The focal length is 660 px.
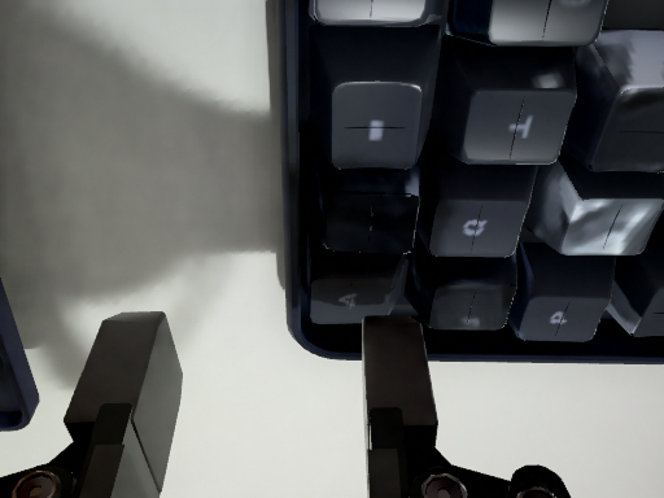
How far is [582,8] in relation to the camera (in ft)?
0.259

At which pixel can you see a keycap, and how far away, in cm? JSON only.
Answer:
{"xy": [384, 117], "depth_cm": 8.9}

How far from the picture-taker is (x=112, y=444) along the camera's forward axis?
0.076m

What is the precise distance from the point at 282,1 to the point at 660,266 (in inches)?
3.10

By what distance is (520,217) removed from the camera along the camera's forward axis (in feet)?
0.332

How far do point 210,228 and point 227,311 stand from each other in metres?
0.023

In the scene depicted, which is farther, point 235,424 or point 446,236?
point 235,424

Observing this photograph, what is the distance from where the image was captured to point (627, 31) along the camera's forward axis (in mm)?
90

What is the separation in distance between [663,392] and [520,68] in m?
0.103

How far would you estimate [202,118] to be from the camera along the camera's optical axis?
10.3 centimetres

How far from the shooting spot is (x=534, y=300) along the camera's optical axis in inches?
4.49

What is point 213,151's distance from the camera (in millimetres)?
107

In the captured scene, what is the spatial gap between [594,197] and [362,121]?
0.037 meters

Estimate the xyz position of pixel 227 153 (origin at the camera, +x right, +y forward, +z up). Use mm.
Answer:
(-17, 108, 15)

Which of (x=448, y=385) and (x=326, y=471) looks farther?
(x=326, y=471)

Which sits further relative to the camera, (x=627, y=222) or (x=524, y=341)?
(x=524, y=341)

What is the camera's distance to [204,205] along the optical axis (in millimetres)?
115

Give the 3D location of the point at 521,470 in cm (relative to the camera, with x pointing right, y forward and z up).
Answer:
(2.1, 7.4, -2.5)
